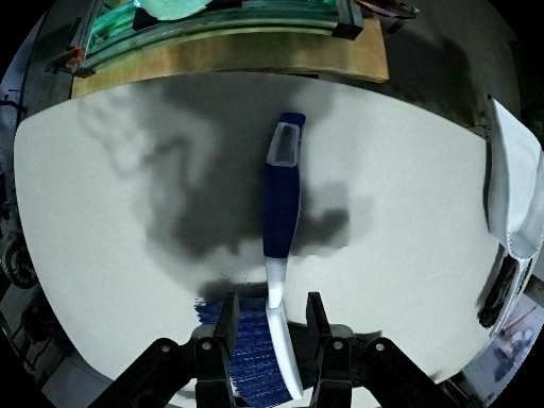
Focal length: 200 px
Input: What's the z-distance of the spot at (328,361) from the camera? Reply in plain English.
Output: 6.3cm or so.
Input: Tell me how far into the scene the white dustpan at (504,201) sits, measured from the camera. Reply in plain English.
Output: About 11.7cm.
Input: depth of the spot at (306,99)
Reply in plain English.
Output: Close to 13.6cm.
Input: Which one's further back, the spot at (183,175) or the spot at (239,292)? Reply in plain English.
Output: The spot at (239,292) is the farther one.
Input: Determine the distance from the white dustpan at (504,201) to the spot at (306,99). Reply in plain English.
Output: Roughly 23.8cm.
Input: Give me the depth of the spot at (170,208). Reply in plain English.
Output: The camera is 15.6cm from the spot at (170,208).
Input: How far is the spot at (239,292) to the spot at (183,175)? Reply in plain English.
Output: It's about 11.4cm.
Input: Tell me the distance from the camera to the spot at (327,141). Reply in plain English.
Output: About 14.4cm.
